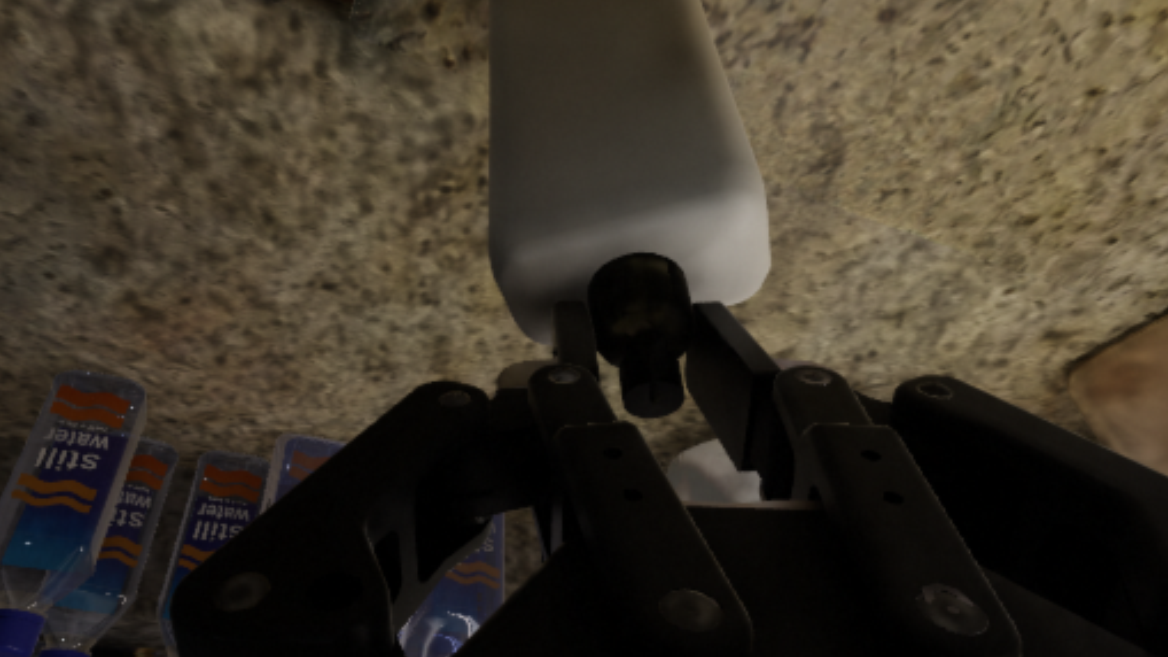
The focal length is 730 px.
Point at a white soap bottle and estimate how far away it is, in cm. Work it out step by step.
Pixel: (623, 148)
Endpoints: (489, 122), (722, 69)
Apparent size = sqrt((722 - 489)^2 + (122 - 69)^2) = 239 px
True size: about 6.1 cm
Distance from the camera = focal length * true size / apparent size = 730 * 6.1 / 239 = 18.6 cm
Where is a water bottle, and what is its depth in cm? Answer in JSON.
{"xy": [58, 478], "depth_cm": 46.1}
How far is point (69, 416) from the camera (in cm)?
48.6
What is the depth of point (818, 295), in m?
0.453
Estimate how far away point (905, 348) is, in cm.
49.6
